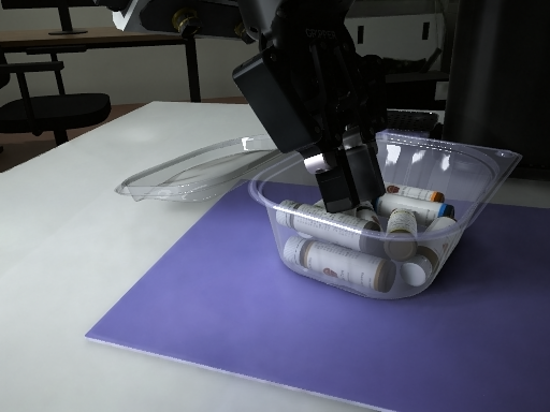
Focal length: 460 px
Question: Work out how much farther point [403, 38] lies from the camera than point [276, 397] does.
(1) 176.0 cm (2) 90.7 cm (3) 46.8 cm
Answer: 1

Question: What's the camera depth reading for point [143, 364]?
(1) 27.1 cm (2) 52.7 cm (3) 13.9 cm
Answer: 1

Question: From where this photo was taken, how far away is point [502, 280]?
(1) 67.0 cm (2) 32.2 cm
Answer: 2

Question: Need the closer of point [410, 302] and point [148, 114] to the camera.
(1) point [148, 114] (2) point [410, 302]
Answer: 2

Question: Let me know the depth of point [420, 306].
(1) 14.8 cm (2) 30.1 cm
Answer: 2

